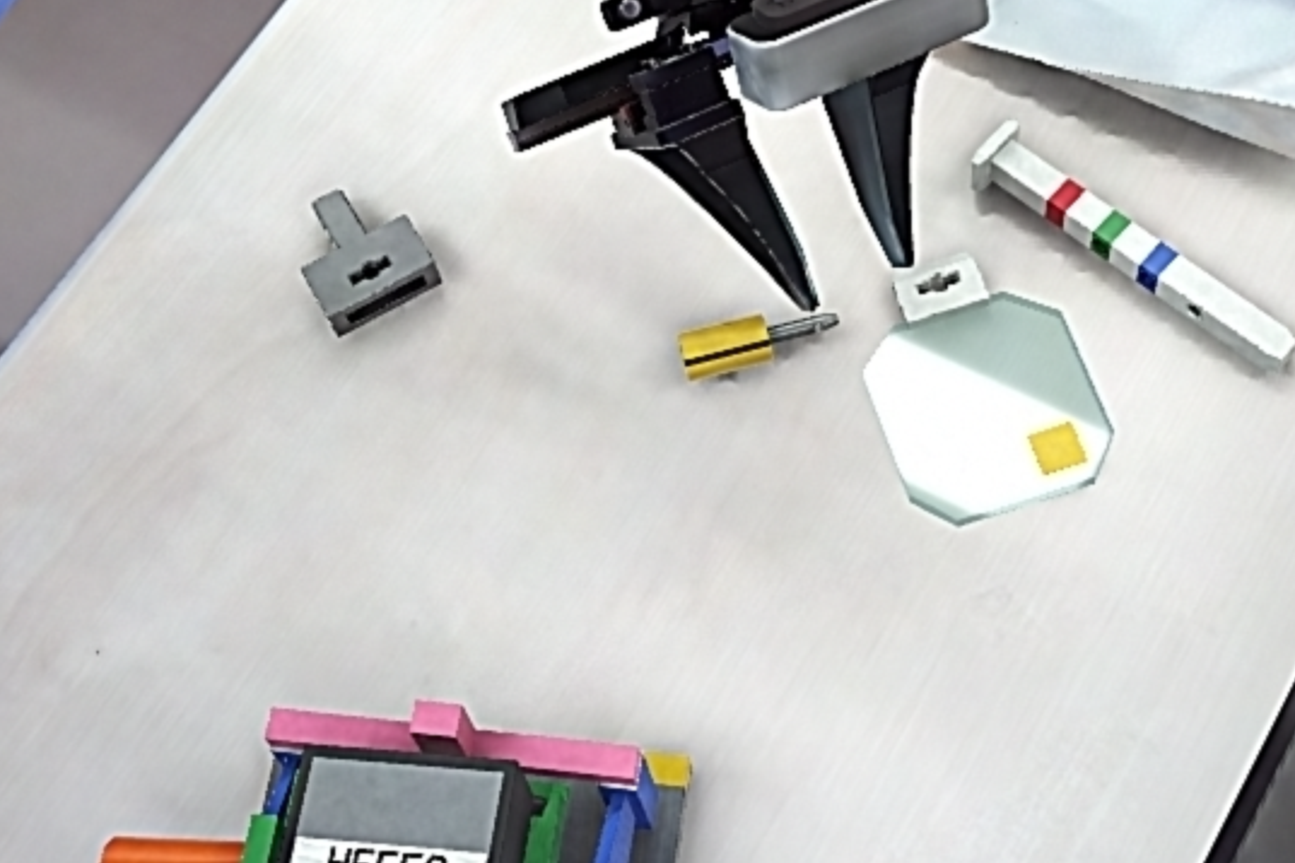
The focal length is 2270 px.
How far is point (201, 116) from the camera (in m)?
0.856
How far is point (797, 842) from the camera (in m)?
0.704
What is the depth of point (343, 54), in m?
0.864
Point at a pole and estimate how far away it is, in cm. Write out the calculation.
Position in the image: (1124, 237)
Opposite edges: (982, 144), (1277, 373)
Apparent size = sqrt((1277 - 982)^2 + (373 - 144)^2) = 373 px
Physical size ≈ 12.9 cm
Distance from the camera = focal length * physical size / apparent size = 2270 * 12.9 / 373 = 78.5 cm
